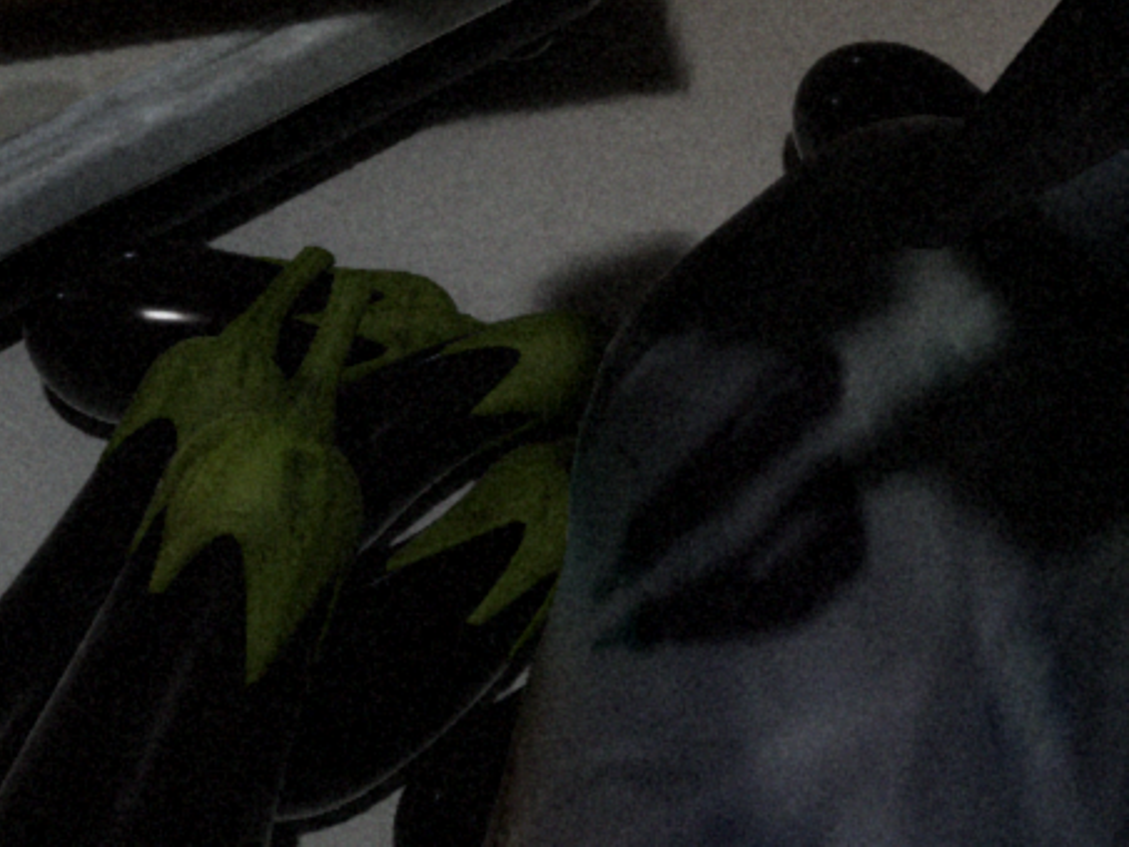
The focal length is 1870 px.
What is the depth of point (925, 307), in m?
0.398
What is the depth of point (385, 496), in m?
0.600
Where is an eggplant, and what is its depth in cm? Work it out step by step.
Pixel: (247, 554)
Edges: (132, 543), (323, 642)
Size in the image = √((323 − 132)² + (642 − 543)²) = 215 px
Actual size ≈ 5.8 cm
Depth = focal length × actual size / size in the image = 1870 × 5.8 / 215 = 50.4 cm
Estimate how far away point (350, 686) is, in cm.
53.4
